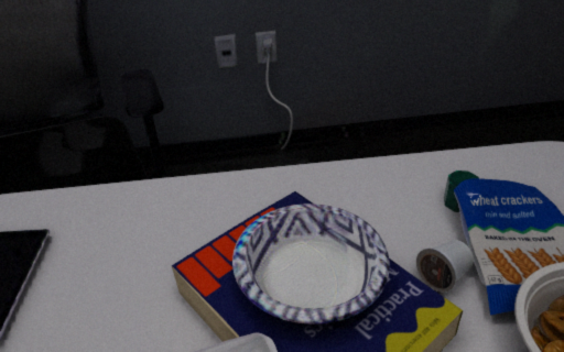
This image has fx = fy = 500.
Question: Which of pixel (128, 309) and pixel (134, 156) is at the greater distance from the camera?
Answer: pixel (134, 156)

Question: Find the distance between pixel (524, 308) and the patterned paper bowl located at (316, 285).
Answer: about 0.19 m

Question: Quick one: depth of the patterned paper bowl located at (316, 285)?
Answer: about 0.50 m

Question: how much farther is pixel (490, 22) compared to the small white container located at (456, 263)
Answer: about 1.28 m

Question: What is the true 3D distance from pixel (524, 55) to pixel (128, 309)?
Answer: about 1.85 m

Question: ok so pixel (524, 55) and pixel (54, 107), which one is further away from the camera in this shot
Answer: pixel (524, 55)

